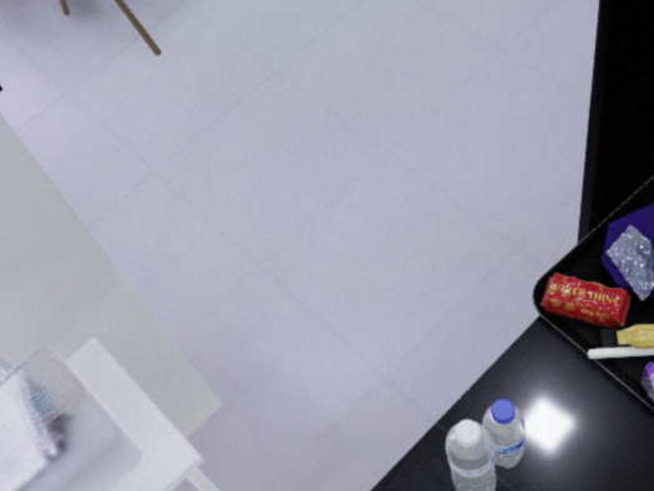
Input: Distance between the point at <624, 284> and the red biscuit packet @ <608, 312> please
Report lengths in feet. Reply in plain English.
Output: From the point at <624, 284> to the red biscuit packet @ <608, 312> it is 0.2 feet.
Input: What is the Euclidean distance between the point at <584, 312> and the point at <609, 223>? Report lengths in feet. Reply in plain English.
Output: From the point at <584, 312> to the point at <609, 223> it is 0.5 feet.
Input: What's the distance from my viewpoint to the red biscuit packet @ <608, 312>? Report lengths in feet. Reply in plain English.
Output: The red biscuit packet @ <608, 312> has a depth from the camera of 4.5 feet.
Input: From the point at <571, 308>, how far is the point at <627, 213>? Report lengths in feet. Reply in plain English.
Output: The distance separating the point at <571, 308> and the point at <627, 213> is roughly 0.7 feet.
